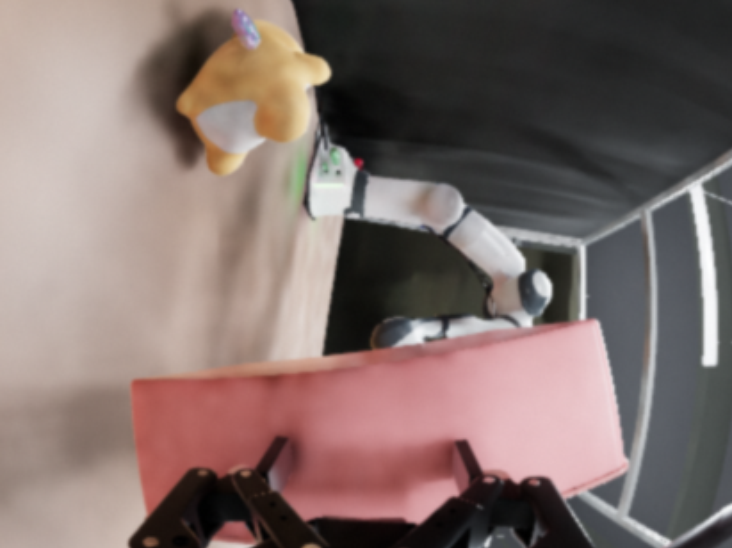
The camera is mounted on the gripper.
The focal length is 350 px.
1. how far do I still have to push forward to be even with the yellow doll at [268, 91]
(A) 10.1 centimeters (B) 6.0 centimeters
A
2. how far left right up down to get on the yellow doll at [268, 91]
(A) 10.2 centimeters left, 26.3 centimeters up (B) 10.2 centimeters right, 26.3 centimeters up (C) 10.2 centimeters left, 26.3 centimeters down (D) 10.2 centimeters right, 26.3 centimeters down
A
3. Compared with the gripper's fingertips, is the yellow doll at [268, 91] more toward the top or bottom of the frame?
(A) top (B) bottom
A
